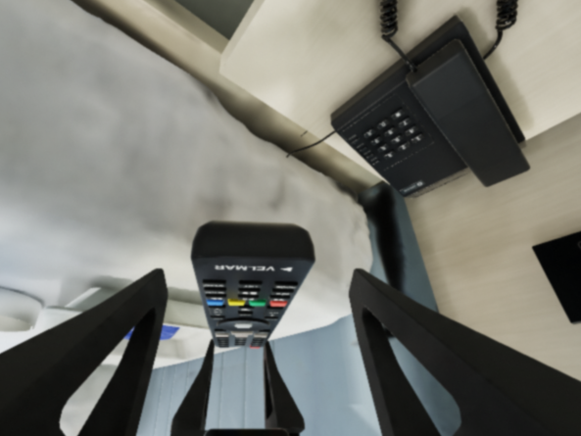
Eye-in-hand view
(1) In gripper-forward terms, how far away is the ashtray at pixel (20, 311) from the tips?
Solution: To be level with the ashtray, the gripper must still advance 15.0 centimeters.
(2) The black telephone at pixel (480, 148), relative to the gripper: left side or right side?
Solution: To bring the tool in line with the black telephone, nudge it right.
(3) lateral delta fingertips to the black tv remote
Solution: Measured left/right from the fingertips, the black tv remote sits 0.8 centimeters left.
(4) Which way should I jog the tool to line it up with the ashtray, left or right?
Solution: To grasp the ashtray, the jaws have to slide left.
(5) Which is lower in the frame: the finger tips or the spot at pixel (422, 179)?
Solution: The finger tips are lower in the frame.
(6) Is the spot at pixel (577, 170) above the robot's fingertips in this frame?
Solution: Yes.
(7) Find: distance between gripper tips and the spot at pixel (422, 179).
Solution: Distance from the fingertips to the spot at pixel (422, 179): 35.3 centimeters.
